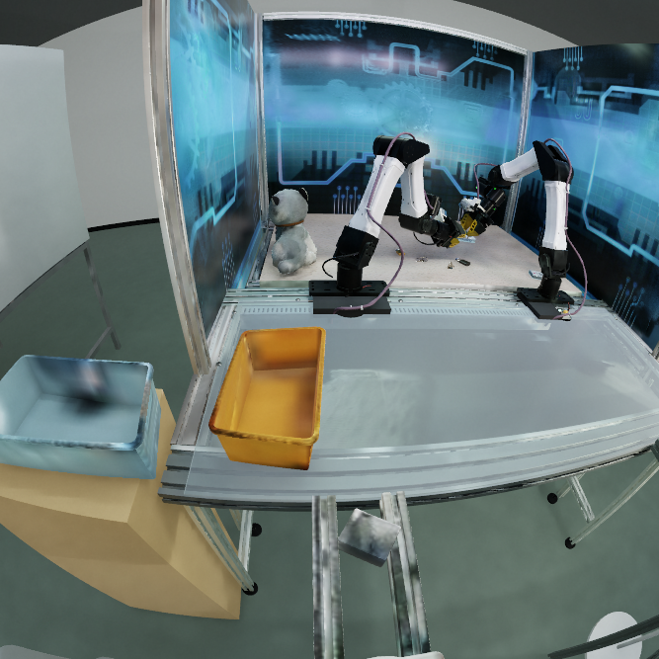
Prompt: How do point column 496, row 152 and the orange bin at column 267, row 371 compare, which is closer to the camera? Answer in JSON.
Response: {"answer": "orange bin at column 267, row 371"}

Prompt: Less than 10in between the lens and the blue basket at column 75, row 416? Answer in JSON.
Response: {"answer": false}

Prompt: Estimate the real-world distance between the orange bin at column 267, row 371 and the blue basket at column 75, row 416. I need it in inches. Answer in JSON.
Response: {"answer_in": 13.8}

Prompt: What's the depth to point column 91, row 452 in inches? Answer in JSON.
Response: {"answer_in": 12.8}

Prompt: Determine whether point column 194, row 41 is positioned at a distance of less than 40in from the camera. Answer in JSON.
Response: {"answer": true}

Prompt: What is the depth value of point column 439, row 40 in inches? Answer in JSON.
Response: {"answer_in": 42.2}

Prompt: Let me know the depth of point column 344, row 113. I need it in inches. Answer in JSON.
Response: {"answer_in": 49.9}

